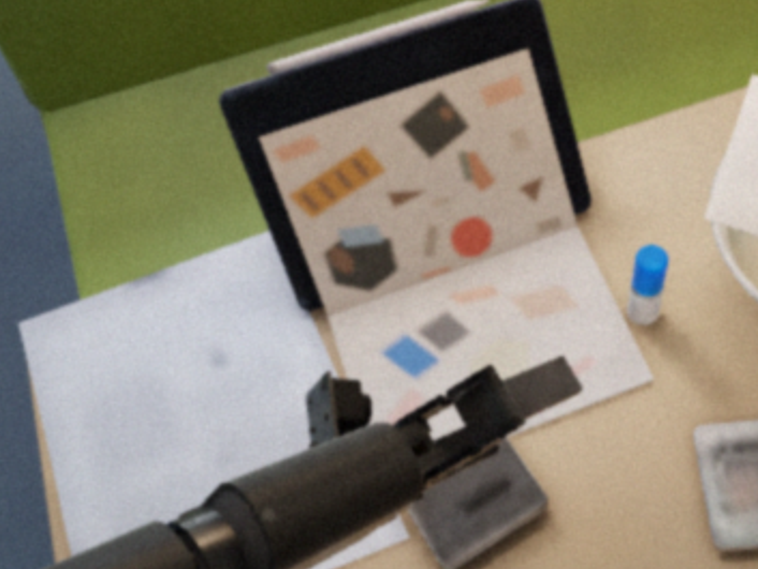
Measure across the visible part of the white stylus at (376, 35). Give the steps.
Actual size ≈ 17.2 cm
Edge pixels: (268, 69), (489, 0)
Size in the image = √((489 − 268)² + (69 − 0)²) = 232 px
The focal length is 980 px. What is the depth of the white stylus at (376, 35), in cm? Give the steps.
Depth = focal length × actual size ÷ size in the image = 980 × 17.2 ÷ 232 = 72.7 cm
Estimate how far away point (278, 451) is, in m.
0.72
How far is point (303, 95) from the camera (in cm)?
71.9
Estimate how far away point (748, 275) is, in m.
0.70
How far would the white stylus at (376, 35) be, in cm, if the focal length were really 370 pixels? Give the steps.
Depth = focal length × actual size ÷ size in the image = 370 × 17.2 ÷ 232 = 27.4 cm
